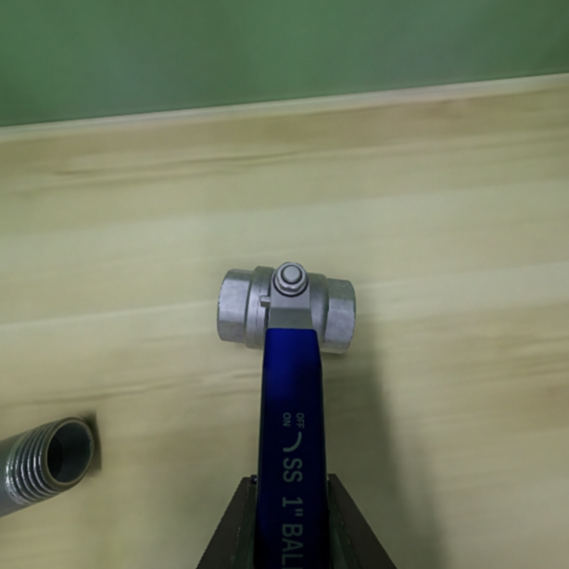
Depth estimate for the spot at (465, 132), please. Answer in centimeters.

18.9 cm.

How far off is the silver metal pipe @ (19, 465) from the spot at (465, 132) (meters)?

0.324 m.

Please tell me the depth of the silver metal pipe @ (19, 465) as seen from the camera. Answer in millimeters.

103 mm.

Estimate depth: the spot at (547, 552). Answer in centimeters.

12.3 cm.

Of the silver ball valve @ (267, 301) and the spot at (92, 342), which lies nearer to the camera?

The silver ball valve @ (267, 301).

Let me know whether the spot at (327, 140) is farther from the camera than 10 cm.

Yes.

